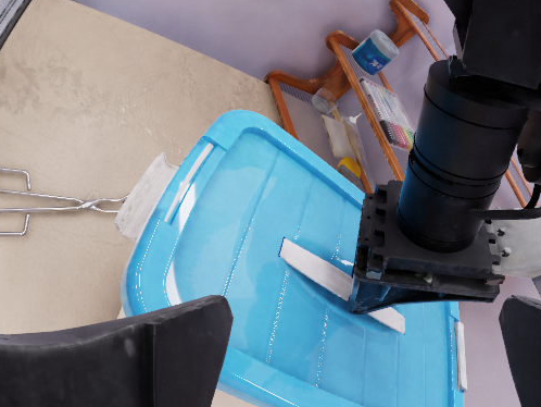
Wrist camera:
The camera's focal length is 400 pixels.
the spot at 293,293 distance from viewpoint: 0.282 meters
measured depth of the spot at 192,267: 0.246 meters
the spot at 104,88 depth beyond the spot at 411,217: 0.281 meters
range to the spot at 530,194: 0.493 meters
